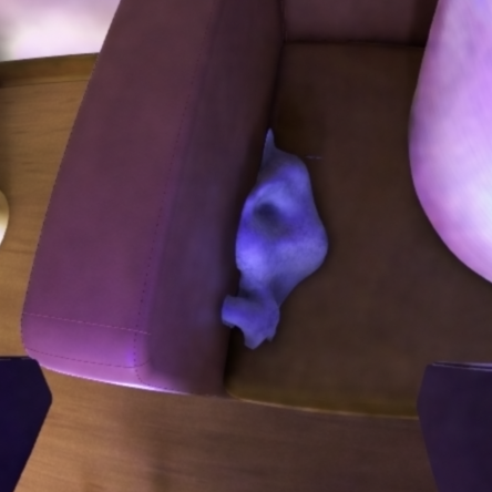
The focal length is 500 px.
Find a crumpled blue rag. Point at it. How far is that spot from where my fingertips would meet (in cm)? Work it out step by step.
Where the fingertips would meet: at (225, 384), depth ≈ 9.0 cm
Crumpled blue rag: at (272, 208), depth ≈ 51.9 cm
Ahead = object depth - fingertip depth = 51.9 - 9.0 = 42.9 cm
Right of the fingertips ≈ 0.0 cm
Down from the fingertips ≈ -8.3 cm
Straight-line distance = sqrt(ahead^2 + right^2 + down^2) = sqrt(42.9^2 + 0.0^2 + (-8.3)^2) = 43.7 cm
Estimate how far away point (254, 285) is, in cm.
49.7
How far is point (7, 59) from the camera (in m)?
1.144
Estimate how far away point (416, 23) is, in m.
0.606
